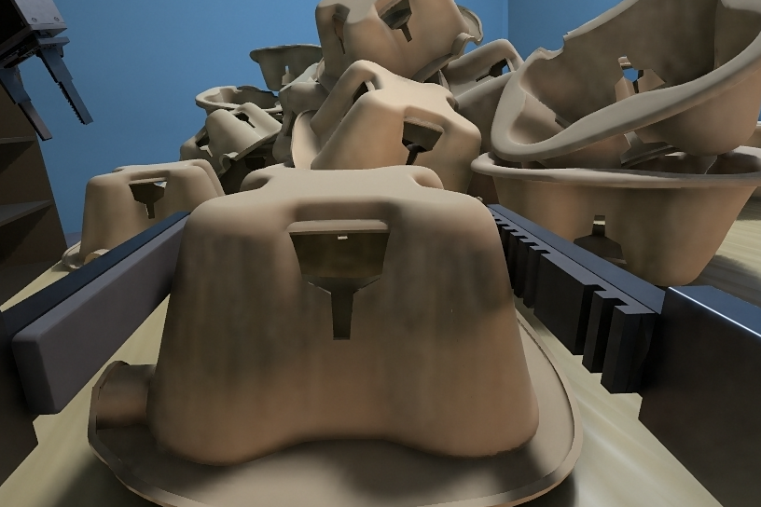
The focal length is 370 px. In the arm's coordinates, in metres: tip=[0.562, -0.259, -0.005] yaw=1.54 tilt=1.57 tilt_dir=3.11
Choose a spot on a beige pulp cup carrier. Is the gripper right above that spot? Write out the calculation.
Beige pulp cup carrier: pixel (438, 37)
Spot straight below the gripper: (351, 366)
Offset right in the image ≈ 0.066 m
Offset up in the image ≈ 0.148 m
Image right, in the arm's axes = (cos(yaw), sin(yaw)) = (cos(1.54), sin(1.54)) = (0.031, 1.000)
Image up, in the arm's axes = (-sin(yaw), cos(yaw)) = (-1.000, 0.031)
Move = offset right * image right + offset up * image up = 0.066 * (0.031, 1.000) + 0.148 * (-1.000, 0.031) = (-0.146, 0.071) m
Target = tip + move = (0.562, -0.259) + (-0.146, 0.071) = (0.416, -0.188) m
Distance to move = sqrt((-0.146)^2 + 0.071^2) = 0.162 m
Lined up (within 0.02 m)? 0.162 >= 0.02, so no
